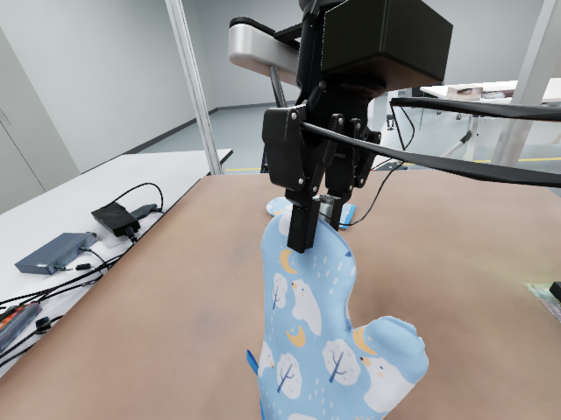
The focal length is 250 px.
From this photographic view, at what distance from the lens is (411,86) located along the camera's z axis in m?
0.201

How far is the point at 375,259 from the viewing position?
1.904 ft

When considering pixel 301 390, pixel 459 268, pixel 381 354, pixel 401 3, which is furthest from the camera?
pixel 459 268

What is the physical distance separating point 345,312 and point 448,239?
0.522m

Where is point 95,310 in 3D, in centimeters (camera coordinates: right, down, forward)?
(-39.4, 21.3, 53.9)

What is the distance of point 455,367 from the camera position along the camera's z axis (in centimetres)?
37.3

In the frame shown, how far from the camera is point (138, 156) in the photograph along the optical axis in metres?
1.583

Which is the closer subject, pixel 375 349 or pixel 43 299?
pixel 375 349

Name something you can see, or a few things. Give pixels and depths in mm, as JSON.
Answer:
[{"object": "big adapter", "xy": [118, 223], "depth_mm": 772}, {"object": "blue oven mitt", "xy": [303, 342], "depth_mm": 254}, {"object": "flat rectangular box", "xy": [61, 244], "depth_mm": 736}]

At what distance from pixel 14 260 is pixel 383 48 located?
1.067 metres

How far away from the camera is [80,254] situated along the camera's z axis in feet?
2.433

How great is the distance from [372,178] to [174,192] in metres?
0.787

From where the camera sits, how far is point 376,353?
19.2 cm

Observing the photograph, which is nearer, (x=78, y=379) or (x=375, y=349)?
(x=375, y=349)

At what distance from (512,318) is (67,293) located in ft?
3.011

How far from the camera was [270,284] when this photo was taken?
0.291 meters

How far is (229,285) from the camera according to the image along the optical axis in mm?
558

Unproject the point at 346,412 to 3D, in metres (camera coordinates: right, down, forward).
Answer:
(0.057, 0.174, 0.217)
